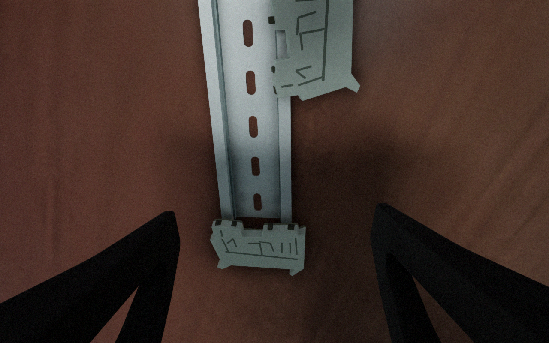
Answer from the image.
(1) What is the distance between the camera and the grey terminal block at (257, 246)?
Solution: ~16.9 cm.
(2) The point at (486, 15) is how far from the camera?
Solution: ~12.8 cm.
(3) Ranking the point at (128, 3) and the point at (408, 258) by distance from the camera, which comes out farther?
Solution: The point at (128, 3).
(4) What distance separates the point at (31, 219) from the camera?
Solution: ~19.3 cm.
